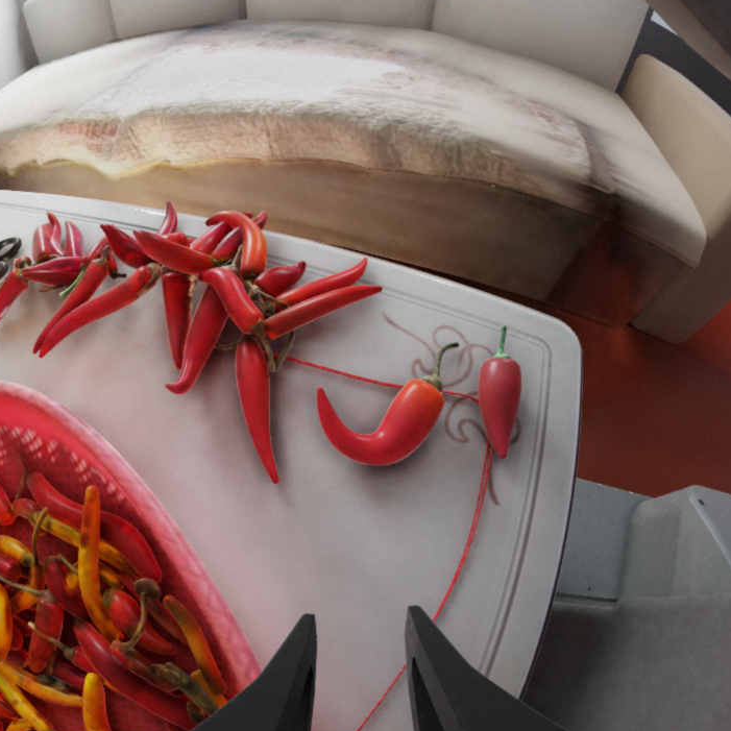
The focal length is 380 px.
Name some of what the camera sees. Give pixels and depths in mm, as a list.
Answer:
- orange red chili (409, 430): 177 mm
- yellow chili (96, 690): 94 mm

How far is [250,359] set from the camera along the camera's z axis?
192 millimetres

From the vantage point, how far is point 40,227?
0.22 meters

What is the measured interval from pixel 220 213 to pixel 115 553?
0.722ft

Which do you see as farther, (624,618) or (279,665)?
(624,618)

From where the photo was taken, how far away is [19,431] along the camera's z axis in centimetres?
15.4

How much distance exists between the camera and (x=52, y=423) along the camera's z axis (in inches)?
5.53

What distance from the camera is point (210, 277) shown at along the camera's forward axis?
0.20m

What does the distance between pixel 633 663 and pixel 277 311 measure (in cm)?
33.3

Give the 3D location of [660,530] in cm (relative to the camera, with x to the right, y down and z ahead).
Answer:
(37.1, 20.7, 34.2)

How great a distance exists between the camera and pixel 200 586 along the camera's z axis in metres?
0.11

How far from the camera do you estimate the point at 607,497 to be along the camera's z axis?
0.43 metres

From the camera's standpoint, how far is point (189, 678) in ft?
0.33

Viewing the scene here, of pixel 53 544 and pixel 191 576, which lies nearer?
pixel 191 576

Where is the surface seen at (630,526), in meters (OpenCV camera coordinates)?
(0.371, 0.225, 0.405)

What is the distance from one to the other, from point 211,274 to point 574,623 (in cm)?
38.8

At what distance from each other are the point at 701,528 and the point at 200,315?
53.0 cm

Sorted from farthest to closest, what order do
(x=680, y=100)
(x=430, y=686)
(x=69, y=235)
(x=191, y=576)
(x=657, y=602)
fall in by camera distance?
(x=680, y=100), (x=69, y=235), (x=657, y=602), (x=191, y=576), (x=430, y=686)
